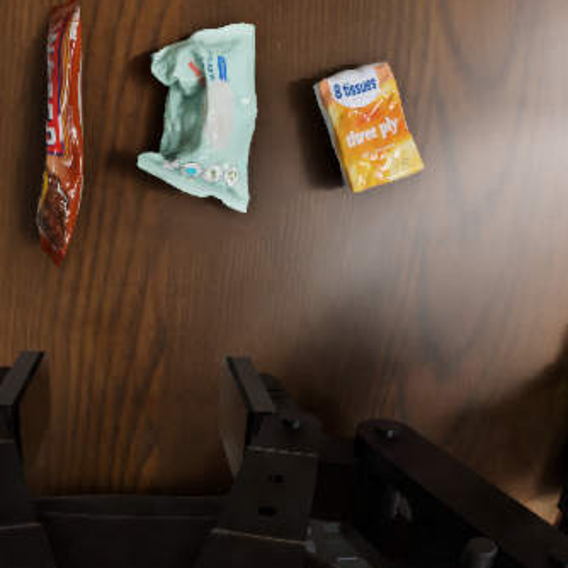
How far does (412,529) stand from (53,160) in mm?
313

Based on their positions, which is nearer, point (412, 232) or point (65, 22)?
point (65, 22)

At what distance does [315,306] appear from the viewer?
16.64 inches

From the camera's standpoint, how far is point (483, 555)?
0.078 m

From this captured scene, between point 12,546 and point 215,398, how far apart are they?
377mm

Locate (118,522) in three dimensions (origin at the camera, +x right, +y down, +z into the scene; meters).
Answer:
(-0.023, 0.036, 0.080)

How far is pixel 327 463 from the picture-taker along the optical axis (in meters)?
0.112

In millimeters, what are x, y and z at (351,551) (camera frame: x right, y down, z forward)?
(49, 171, 352)

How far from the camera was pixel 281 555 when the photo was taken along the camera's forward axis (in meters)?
0.066

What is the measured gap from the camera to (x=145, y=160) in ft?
1.147

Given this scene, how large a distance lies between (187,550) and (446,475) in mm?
48

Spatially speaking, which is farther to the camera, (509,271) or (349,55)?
(509,271)

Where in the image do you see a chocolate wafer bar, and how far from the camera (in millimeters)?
(65, 124), 333 millimeters

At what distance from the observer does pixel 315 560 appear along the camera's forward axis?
0.254 feet

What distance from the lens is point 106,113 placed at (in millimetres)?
371

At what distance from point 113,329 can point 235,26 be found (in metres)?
0.229

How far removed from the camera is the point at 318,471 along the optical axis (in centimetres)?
11.3

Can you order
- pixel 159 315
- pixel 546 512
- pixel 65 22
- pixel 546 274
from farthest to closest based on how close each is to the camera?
pixel 546 512 → pixel 546 274 → pixel 159 315 → pixel 65 22
